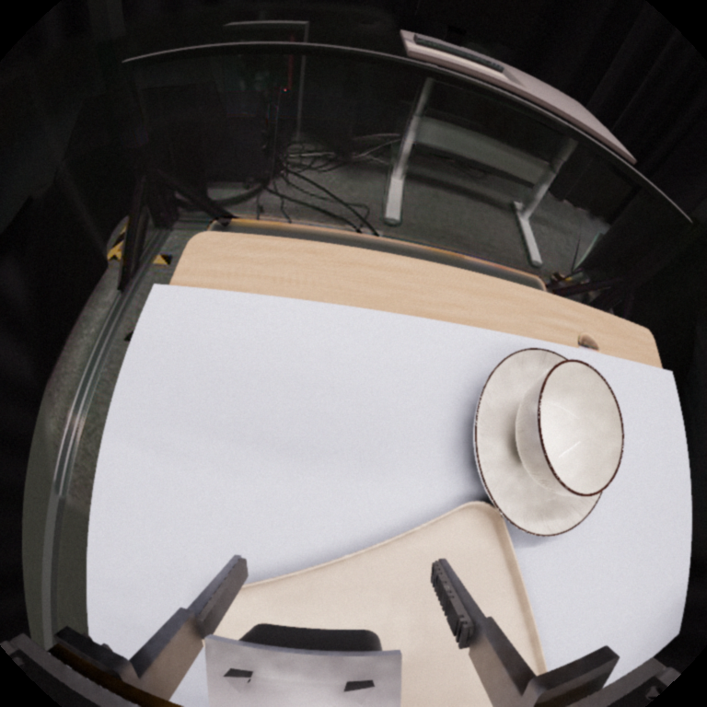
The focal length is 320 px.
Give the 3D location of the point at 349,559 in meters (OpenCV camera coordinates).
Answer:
(-0.003, 0.156, 0.204)

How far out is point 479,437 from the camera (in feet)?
0.784

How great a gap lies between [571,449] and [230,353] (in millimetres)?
334

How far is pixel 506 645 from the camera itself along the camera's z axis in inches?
2.29

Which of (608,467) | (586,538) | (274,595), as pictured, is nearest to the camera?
(274,595)

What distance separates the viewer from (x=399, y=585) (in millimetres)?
201

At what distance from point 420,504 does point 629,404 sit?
33.5cm

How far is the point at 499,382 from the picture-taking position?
267 mm

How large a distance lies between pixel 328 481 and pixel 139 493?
6.24 inches

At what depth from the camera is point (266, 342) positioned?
269 mm

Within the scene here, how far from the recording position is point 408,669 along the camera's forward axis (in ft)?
0.547

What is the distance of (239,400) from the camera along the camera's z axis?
0.804 ft

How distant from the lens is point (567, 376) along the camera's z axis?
0.249 meters

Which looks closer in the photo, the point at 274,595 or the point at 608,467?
the point at 274,595

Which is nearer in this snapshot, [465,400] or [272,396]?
[272,396]

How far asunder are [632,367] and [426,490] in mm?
379

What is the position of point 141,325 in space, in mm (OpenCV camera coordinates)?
(-203, -27, 255)
